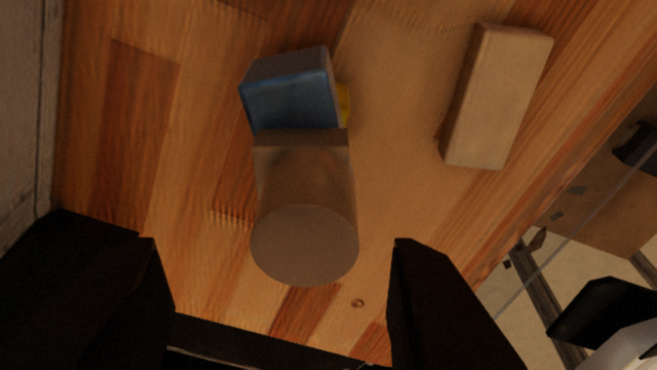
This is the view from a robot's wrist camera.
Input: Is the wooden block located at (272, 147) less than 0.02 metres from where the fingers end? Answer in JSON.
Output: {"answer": false}
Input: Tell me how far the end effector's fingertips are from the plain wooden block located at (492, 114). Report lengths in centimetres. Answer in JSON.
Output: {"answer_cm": 13.0}
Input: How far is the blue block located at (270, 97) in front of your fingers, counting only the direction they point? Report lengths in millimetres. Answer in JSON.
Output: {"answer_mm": 58}
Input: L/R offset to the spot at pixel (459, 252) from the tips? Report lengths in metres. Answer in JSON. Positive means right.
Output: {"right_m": 0.088}
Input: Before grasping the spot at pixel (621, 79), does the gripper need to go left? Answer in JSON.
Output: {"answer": false}
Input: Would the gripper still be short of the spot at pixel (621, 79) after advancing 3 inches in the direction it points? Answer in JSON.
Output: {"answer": true}
